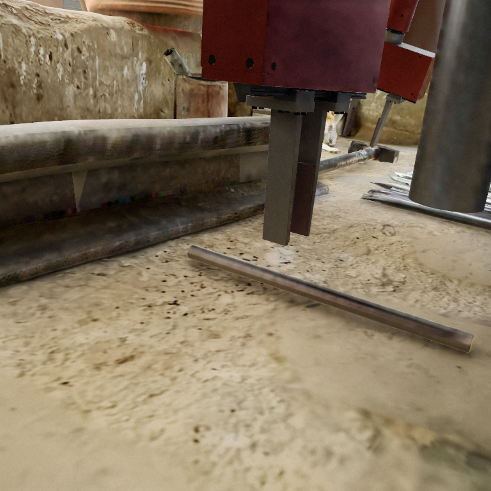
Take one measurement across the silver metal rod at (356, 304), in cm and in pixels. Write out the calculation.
True size: about 23.1 cm
Endpoints: (189, 248), (472, 344)
Size in pixels = sqrt((472 - 189)^2 + (344 - 248)^2) = 299 px
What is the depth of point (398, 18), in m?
0.783
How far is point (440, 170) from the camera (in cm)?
12.2
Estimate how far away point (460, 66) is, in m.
0.114
